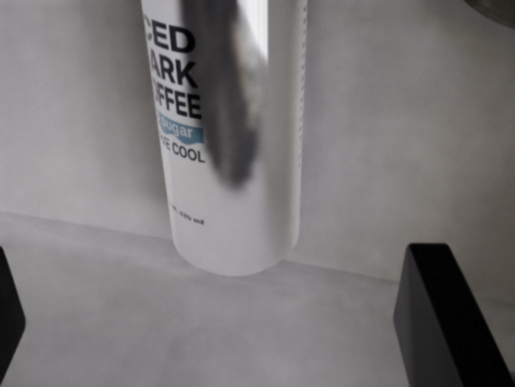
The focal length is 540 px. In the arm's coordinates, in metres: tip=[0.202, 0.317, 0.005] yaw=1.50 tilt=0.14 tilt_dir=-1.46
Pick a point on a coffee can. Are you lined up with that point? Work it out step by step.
Coffee can: pixel (206, 57)
Where the gripper would land: (264, 81)
Gap right in the image ≈ -0.018 m
Gap up in the image ≈ 0.009 m
Image right, in the arm's axes = (cos(yaw), sin(yaw)) = (cos(1.50), sin(1.50)) = (0.071, 0.997)
Image up, in the arm's axes = (-sin(yaw), cos(yaw)) = (-0.997, 0.071)
Move = gap right × image right + gap up × image up = -0.018 × (0.071, 0.997) + 0.009 × (-0.997, 0.071) = (-0.010, -0.017) m
Goal = tip + move = (0.202, 0.317) + (-0.010, -0.017) = (0.192, 0.300) m
Length of the move = √((-0.010)² + (-0.017)²) = 0.01972 m
Lined up (within 0.02 m)? 0.01972 < 0.02, so yes
